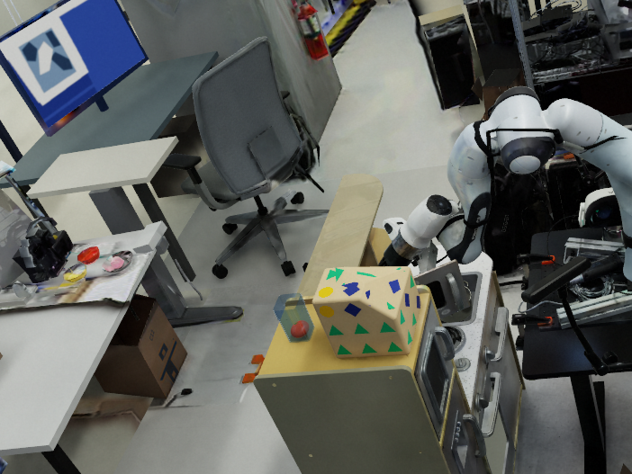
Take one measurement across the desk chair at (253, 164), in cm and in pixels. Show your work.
True size ≈ 60.5 cm
Endpoints: (183, 191), (303, 145)
Apparent size = √((303 - 183)² + (191 - 145)²) = 129 px
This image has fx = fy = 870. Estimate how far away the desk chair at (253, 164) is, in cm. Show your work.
Depth = focal length · true size / apparent size = 870 · 60.5 / 129 = 408.0 cm
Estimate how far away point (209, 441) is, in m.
3.42
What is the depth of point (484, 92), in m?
3.77
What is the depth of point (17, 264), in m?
3.60
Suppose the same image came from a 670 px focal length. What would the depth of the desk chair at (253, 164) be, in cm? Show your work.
Depth = focal length · true size / apparent size = 670 · 60.5 / 129 = 314.2 cm
